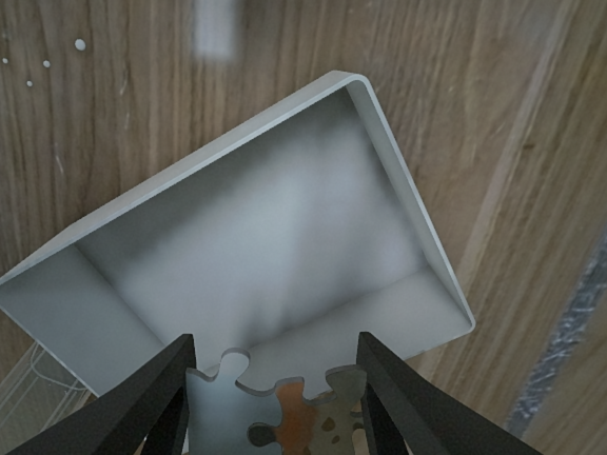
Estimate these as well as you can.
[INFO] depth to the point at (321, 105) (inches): 7
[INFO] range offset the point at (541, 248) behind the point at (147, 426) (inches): 5
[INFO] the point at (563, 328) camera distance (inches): 9
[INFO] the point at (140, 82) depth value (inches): 7
